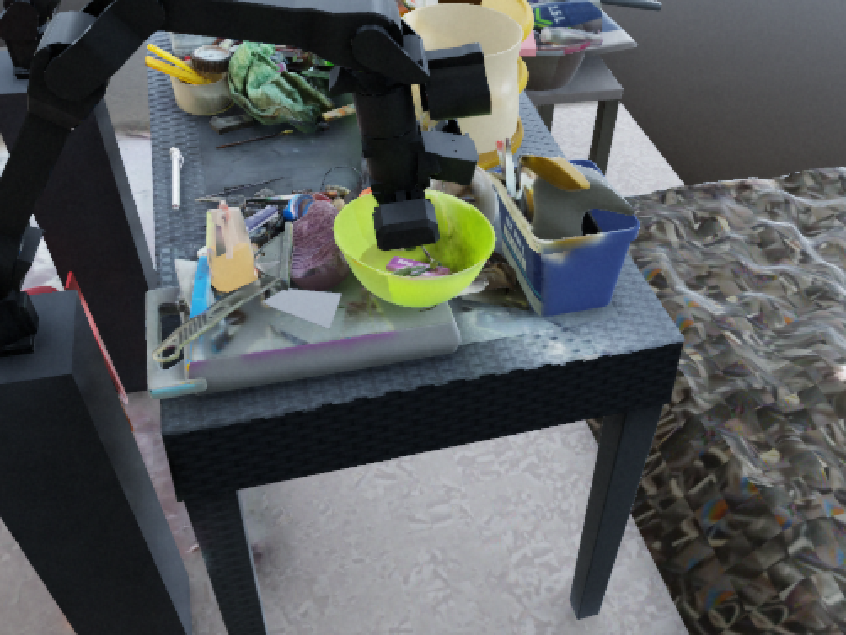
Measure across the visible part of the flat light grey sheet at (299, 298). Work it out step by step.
Real size ≈ 6.8 cm
Edges: (279, 292), (335, 311)
Apparent size = sqrt((335 - 279)^2 + (311 - 292)^2) = 59 px
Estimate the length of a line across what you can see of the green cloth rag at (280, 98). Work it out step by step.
Real size ≈ 16.5 cm
Edges: (233, 53), (315, 132)
Apparent size = sqrt((315 - 233)^2 + (132 - 53)^2) = 114 px
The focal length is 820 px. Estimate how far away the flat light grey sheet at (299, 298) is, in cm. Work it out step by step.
Depth = focal length * real size / apparent size = 820 * 6.8 / 59 = 94.5 cm
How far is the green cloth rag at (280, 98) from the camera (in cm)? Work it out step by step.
Depth = focal length * real size / apparent size = 820 * 16.5 / 114 = 118.7 cm
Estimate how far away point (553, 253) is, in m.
0.94
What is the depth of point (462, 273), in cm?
85.6
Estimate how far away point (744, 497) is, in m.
1.52
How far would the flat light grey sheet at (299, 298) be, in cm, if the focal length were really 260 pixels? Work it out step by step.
Depth = focal length * real size / apparent size = 260 * 6.8 / 59 = 30.0 cm
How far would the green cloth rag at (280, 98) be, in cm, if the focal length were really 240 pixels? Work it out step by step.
Depth = focal length * real size / apparent size = 240 * 16.5 / 114 = 34.7 cm
